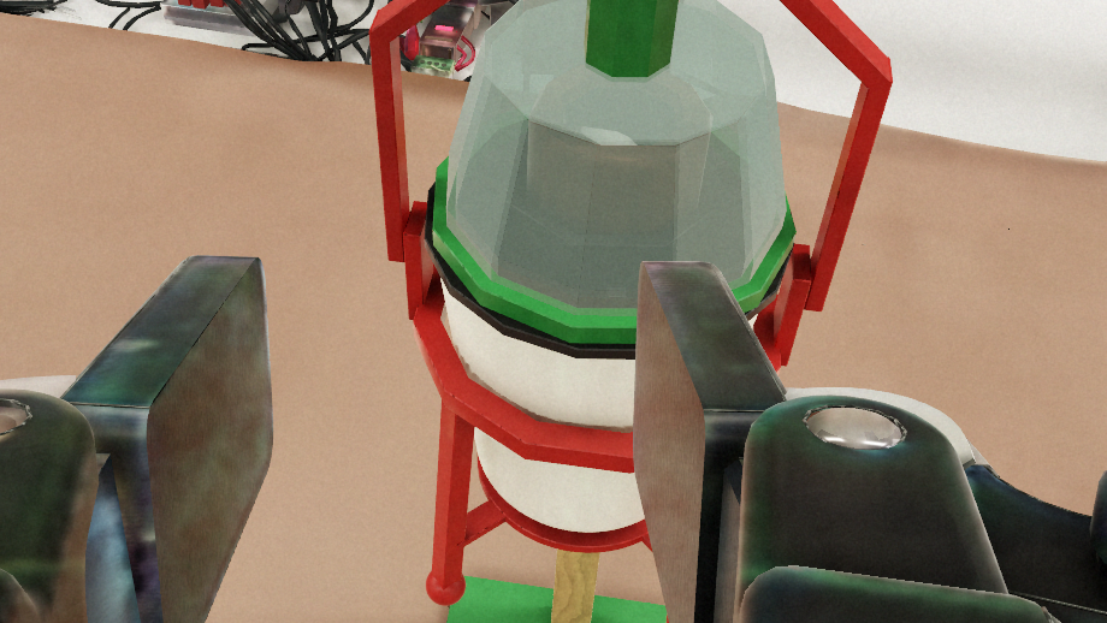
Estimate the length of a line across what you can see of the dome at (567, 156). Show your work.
Physical size ≈ 7.5 cm
Opposite edges: (435, 175), (779, 126)
Size in the image = sqrt((779 - 435)^2 + (175 - 126)^2) = 347 px
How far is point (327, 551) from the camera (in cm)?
64.7
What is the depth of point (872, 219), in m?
0.842
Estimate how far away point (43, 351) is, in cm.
75.0
